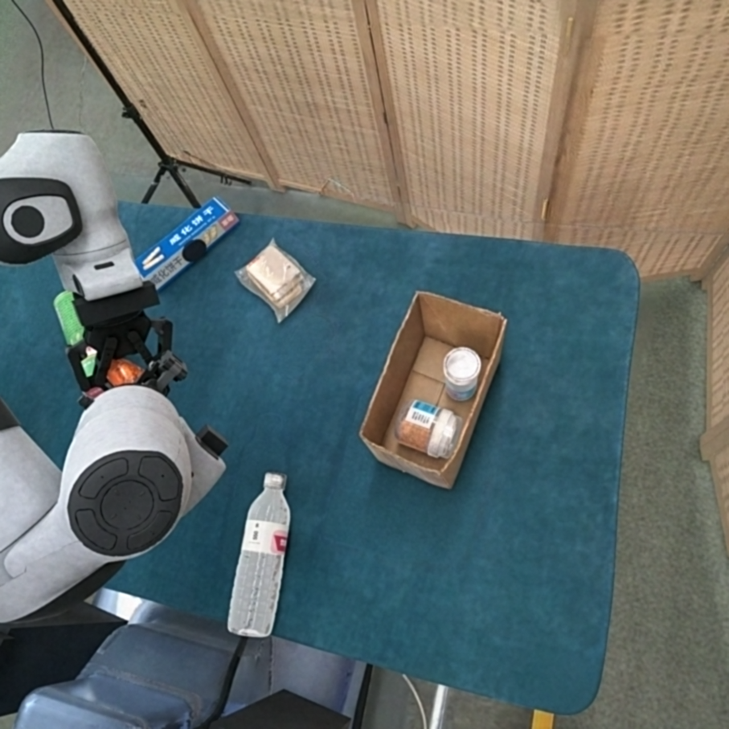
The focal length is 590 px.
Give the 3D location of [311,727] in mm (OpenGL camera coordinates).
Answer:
(-85, -586, -957)

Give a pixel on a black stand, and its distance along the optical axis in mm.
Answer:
[164,165], 1903 mm

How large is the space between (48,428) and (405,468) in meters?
0.637

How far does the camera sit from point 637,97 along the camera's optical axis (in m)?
1.065

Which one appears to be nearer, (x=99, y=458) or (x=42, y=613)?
(x=99, y=458)

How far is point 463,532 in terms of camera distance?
2.795 feet

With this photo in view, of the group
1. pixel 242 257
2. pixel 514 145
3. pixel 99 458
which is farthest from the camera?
pixel 514 145

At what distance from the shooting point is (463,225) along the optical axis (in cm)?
171.0

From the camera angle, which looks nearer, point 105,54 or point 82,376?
point 82,376

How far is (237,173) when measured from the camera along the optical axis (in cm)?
212.6

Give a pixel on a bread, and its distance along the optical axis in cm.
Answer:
(268, 281), 101.1 cm

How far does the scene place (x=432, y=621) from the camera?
81.6 cm

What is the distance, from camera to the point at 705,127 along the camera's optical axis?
1140 millimetres

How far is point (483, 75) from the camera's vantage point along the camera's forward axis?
3.834 feet

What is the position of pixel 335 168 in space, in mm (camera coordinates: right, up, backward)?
(-92, 615, -1857)

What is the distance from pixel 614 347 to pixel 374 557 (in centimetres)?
48.4

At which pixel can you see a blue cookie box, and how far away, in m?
(213, 225), 1.077 m

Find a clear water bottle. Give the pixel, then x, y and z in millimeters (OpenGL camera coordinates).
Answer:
[254,618], at (-149, -343, -799)

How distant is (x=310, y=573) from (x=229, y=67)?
1379 millimetres

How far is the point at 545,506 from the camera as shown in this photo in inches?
33.31

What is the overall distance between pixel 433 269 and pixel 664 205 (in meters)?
0.704

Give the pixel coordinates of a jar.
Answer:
(413, 416)
